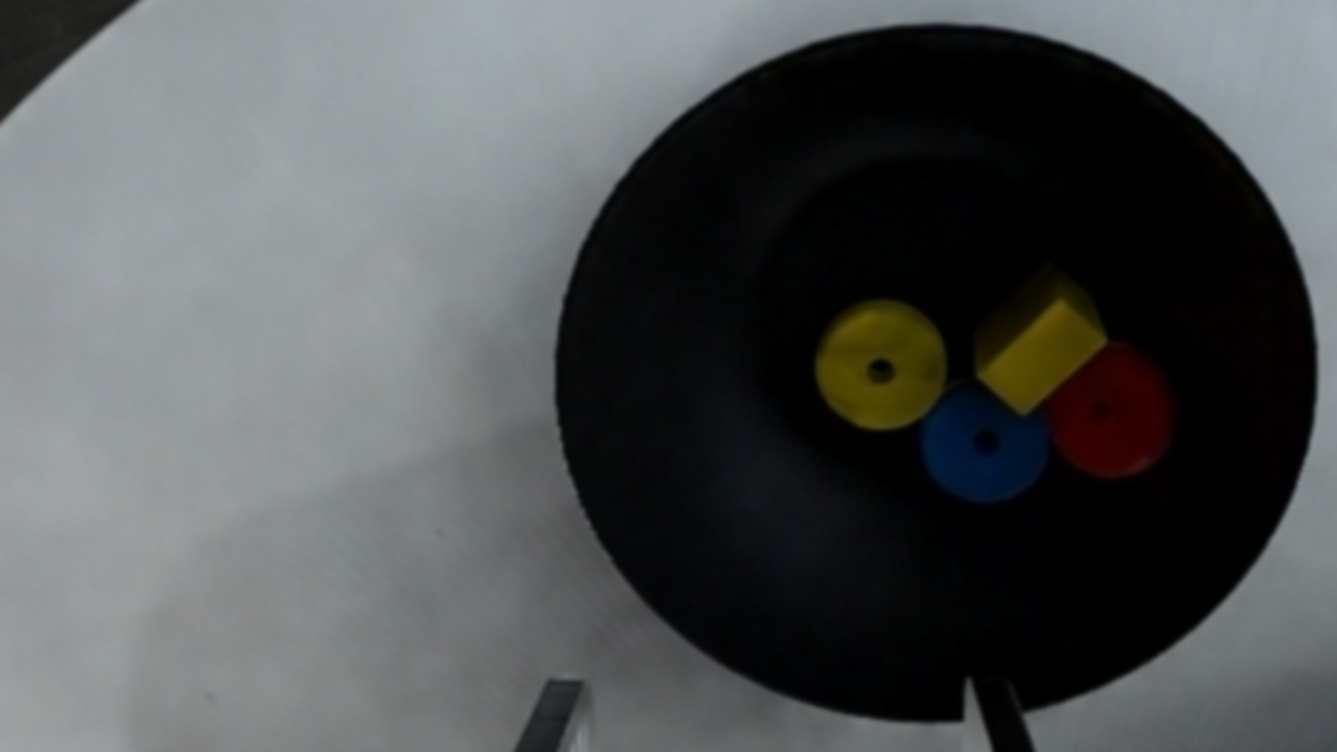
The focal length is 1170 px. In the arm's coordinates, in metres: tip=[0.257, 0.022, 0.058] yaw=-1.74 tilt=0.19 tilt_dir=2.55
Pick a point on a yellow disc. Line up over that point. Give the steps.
Yellow disc: pixel (852, 371)
Spot straight below the gripper: (834, 361)
Gap right in the picture ~ 0.005 m
Gap up in the picture ~ -0.003 m
Picture right, in the arm's axes = (cos(yaw), sin(yaw)) = (cos(-1.74), sin(-1.74)) = (-0.168, -0.986)
Picture up, in the arm's axes = (-sin(yaw), cos(yaw)) = (0.986, -0.168)
Move = gap right * picture right + gap up * picture up = 0.005 * (-0.168, -0.986) + (-0.003) * (0.986, -0.168) = (-0.004, -0.004) m
Target = tip + move = (0.257, 0.022) + (-0.004, -0.004) = (0.253, 0.018) m
Distance to move = sqrt((-0.004)**2 + (-0.004)**2) = 0.006 m
Lined up before the move (within 0.02 m)? 0.006 < 0.02, so yes
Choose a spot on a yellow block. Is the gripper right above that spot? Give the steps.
Yellow block: pixel (1027, 331)
Spot straight below the gripper: (834, 361)
Gap right in the picture ~ 0.049 m
Gap up in the picture ~ 0.017 m
Picture right, in the arm's axes = (cos(yaw), sin(yaw)) = (cos(-1.74), sin(-1.74)) = (-0.168, -0.986)
Picture up, in the arm's axes = (-sin(yaw), cos(yaw)) = (0.986, -0.168)
Move = gap right * picture right + gap up * picture up = 0.049 * (-0.168, -0.986) + 0.017 * (0.986, -0.168) = (0.009, -0.051) m
Target = tip + move = (0.257, 0.022) + (0.009, -0.051) = (0.266, -0.029) m
Distance to move = sqrt(0.009**2 + (-0.051)**2) = 0.052 m
Lined up (within 0.02 m)? 0.052 >= 0.02, so no
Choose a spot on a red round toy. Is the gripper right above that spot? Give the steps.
Red round toy: pixel (1071, 415)
Spot straight below the gripper: (834, 361)
Gap right in the picture ~ 0.064 m
Gap up in the picture ~ -0.011 m
Picture right, in the arm's axes = (cos(yaw), sin(yaw)) = (cos(-1.74), sin(-1.74)) = (-0.168, -0.986)
Picture up, in the arm's axes = (-sin(yaw), cos(yaw)) = (0.986, -0.168)
Move = gap right * picture right + gap up * picture up = 0.064 * (-0.168, -0.986) + (-0.011) * (0.986, -0.168) = (-0.022, -0.061) m
Target = tip + move = (0.257, 0.022) + (-0.022, -0.061) = (0.235, -0.039) m
Distance to move = sqrt((-0.022)**2 + (-0.061)**2) = 0.065 m
Lined up (within 0.02 m)? 0.065 >= 0.02, so no
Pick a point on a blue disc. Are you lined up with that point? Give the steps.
Blue disc: pixel (965, 405)
Spot straight below the gripper: (834, 361)
Gap right in the picture ~ 0.037 m
Gap up in the picture ~ -0.012 m
Picture right, in the arm's axes = (cos(yaw), sin(yaw)) = (cos(-1.74), sin(-1.74)) = (-0.168, -0.986)
Picture up, in the arm's axes = (-sin(yaw), cos(yaw)) = (0.986, -0.168)
Move = gap right * picture right + gap up * picture up = 0.037 * (-0.168, -0.986) + (-0.012) * (0.986, -0.168) = (-0.018, -0.034) m
Target = tip + move = (0.257, 0.022) + (-0.018, -0.034) = (0.239, -0.012) m
Distance to move = sqrt((-0.018)**2 + (-0.034)**2) = 0.038 m
Lined up (within 0.02 m)? 0.038 >= 0.02, so no
